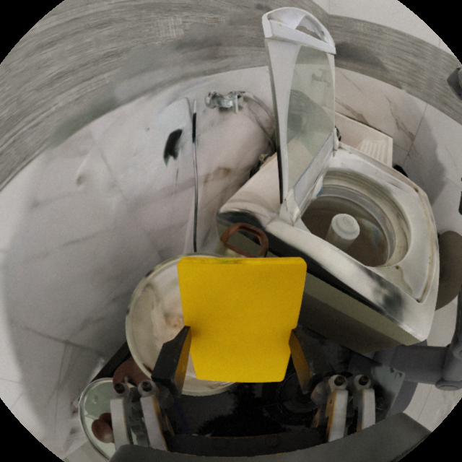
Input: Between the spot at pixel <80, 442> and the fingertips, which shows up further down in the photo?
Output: In the photo, the spot at pixel <80, 442> appears further down.
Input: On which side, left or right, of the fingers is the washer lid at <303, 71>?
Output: Right, judging by the image.
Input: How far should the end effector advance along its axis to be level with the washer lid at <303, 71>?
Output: Something like 17.9 cm.
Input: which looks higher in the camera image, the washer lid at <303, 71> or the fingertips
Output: The washer lid at <303, 71> is higher in the camera image.
